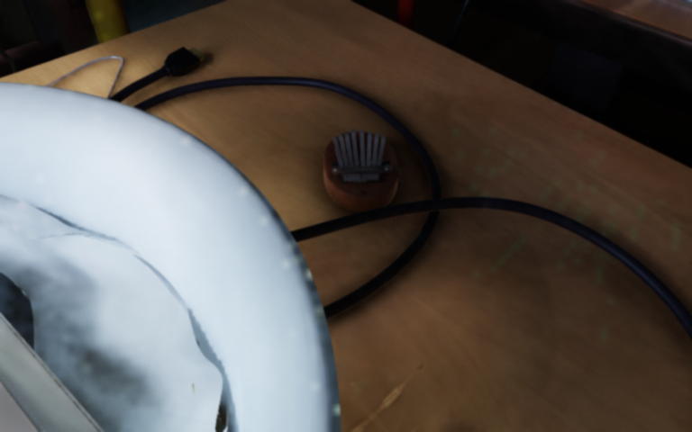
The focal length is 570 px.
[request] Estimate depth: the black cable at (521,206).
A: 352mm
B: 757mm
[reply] A
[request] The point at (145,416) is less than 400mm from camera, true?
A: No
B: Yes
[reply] B
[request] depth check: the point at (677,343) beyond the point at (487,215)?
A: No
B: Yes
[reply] A
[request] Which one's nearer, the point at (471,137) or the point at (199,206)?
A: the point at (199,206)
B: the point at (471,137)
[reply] A
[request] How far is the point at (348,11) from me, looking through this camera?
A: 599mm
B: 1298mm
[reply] A
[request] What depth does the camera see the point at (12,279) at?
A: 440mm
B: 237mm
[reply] B
